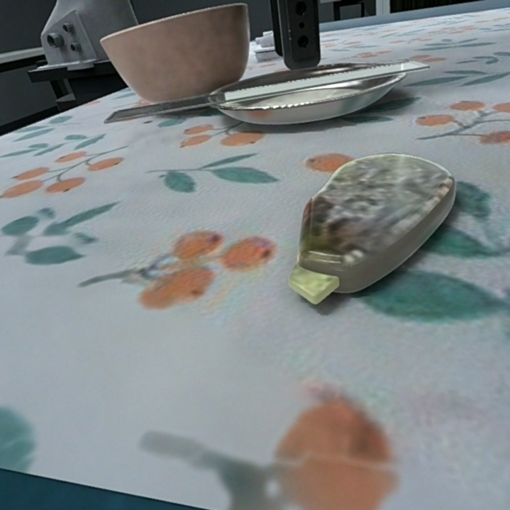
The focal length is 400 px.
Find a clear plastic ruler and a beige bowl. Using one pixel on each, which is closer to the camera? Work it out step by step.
Clear plastic ruler: pixel (177, 107), depth ≈ 25.8 cm
Beige bowl: pixel (169, 72), depth ≈ 29.0 cm
Comparison: 25.8 < 29.0
Closer: clear plastic ruler
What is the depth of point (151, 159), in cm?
23.5
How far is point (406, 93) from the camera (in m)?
0.287
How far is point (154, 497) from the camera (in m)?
0.069
